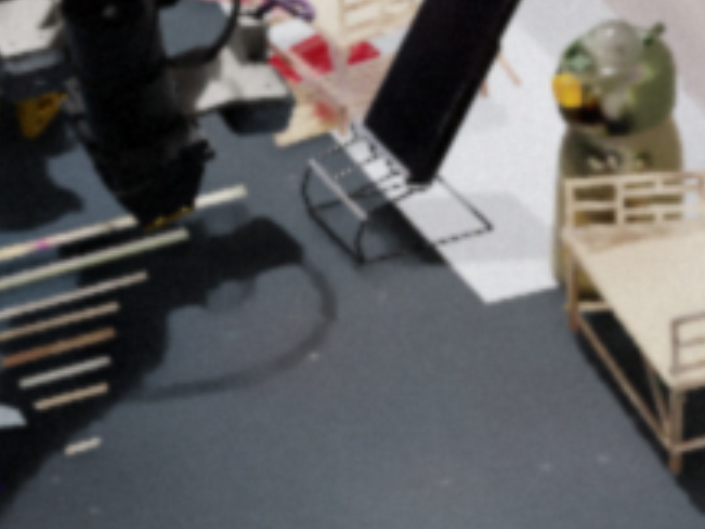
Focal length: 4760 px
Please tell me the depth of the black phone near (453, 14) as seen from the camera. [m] From where the picture was taken, the black phone near (453, 14) is about 2.96 metres away.
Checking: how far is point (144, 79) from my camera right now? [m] The estimated depth of point (144, 79) from the camera is 2.89 metres.
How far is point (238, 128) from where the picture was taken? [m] The distance from the camera to point (238, 128) comes out to 2.95 metres.
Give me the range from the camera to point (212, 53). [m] Point (212, 53) lies at roughly 2.89 metres from the camera.
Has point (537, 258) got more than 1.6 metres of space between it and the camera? Yep
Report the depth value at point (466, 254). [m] The distance between the lens and point (466, 254) is 2.98 metres.
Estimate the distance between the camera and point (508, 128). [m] Point (508, 128) has a depth from the camera of 3.12 metres.
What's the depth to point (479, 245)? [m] In this image, the depth of point (479, 245) is roughly 2.99 metres.
